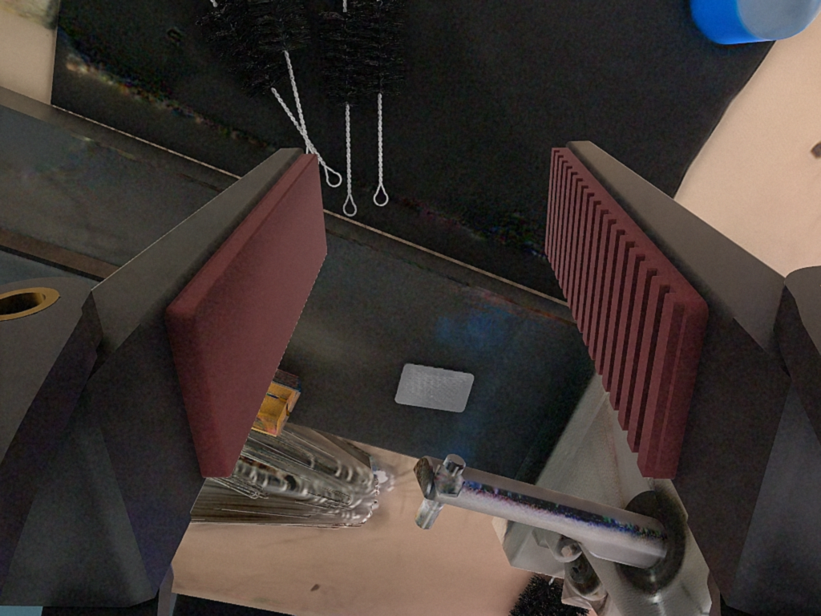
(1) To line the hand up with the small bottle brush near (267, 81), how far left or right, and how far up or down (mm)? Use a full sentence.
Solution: The end effector points straight at the small bottle brush near (267, 81) after shifting 78 millimetres to the left and 3 millimetres up.
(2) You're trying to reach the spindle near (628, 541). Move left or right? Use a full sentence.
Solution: To grasp the spindle near (628, 541), the jaws have to slide right.
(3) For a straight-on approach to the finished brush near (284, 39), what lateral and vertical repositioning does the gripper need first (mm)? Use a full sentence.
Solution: The end effector points straight at the finished brush near (284, 39) after shifting 69 millimetres to the left and 21 millimetres up.
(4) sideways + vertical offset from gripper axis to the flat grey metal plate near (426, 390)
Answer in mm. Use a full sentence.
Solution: Depth aside, aligning with the flat grey metal plate near (426, 390) needs a move of 2 millimetres to the left and 144 millimetres down.
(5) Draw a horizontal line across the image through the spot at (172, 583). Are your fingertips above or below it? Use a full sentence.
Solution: The fingertips appear above the spot at (172, 583) in the image.
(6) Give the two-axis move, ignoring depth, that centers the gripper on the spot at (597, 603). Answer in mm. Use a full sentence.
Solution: For a straight-on approach to the spot at (597, 603), shift the end effector 84 millimetres to the right and 228 millimetres down.
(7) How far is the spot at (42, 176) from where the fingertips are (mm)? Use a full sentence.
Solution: Measured at the fingertips, my distance to the spot at (42, 176) is 208 millimetres.
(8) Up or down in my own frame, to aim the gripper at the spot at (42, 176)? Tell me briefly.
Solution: Shift down.
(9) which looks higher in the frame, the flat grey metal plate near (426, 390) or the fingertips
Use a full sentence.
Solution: In the frame, the fingertips appear higher than the flat grey metal plate near (426, 390).
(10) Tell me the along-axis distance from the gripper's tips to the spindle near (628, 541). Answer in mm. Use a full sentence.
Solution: The forward distance from the fingertips along the tool axis to the spindle near (628, 541) is 46 millimetres.
